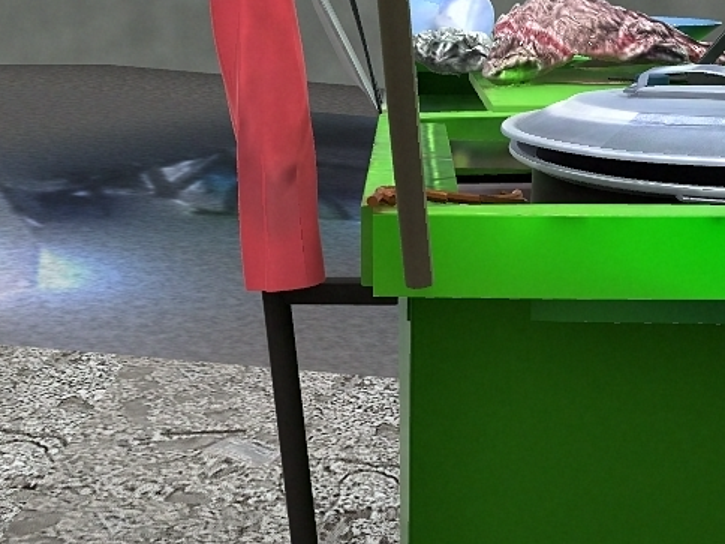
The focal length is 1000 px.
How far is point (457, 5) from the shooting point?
120.2 cm

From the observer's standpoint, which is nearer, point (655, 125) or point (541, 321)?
point (541, 321)

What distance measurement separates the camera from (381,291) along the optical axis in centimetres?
50.8

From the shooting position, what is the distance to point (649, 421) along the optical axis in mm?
541

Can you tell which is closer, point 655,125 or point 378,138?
point 655,125

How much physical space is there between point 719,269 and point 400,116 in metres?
0.176

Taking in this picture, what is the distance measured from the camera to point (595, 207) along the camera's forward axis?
0.510m

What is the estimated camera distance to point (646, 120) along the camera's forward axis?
592 mm

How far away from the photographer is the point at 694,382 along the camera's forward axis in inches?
21.02

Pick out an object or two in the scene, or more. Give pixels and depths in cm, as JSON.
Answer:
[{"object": "crumpled red-white cloth", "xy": [545, 30], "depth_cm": 99.5}]

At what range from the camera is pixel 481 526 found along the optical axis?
0.564 m

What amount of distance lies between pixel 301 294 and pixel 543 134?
0.969ft

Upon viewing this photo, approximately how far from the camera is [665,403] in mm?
538

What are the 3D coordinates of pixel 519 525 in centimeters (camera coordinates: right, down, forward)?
(8.7, 14.1, 56.3)

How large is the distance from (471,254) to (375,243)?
0.048m

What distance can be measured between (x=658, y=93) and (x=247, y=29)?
1.056 ft

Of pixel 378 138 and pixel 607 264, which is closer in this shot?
pixel 607 264

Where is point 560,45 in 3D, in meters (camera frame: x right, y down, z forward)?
(0.196, -0.223, 0.984)
